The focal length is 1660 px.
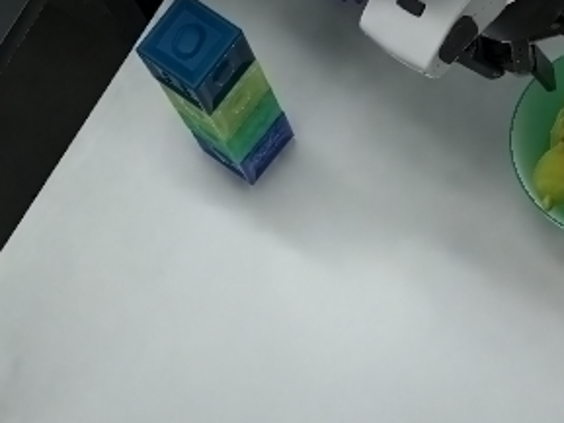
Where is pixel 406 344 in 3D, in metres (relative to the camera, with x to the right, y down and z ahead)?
(0.095, 0.101, 1.261)

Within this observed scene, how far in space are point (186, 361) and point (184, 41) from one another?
27.9 centimetres

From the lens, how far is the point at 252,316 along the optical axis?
4.224ft

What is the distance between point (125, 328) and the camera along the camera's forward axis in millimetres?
1302

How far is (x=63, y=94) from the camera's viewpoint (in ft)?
7.193

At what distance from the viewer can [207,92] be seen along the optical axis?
114.4 centimetres

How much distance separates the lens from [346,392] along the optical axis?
1258 mm

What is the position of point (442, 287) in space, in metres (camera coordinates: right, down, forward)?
(0.122, 0.058, 1.269)

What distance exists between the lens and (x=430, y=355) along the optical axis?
125.5cm

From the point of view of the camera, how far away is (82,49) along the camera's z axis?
2207 mm

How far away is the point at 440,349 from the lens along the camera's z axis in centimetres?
125.5
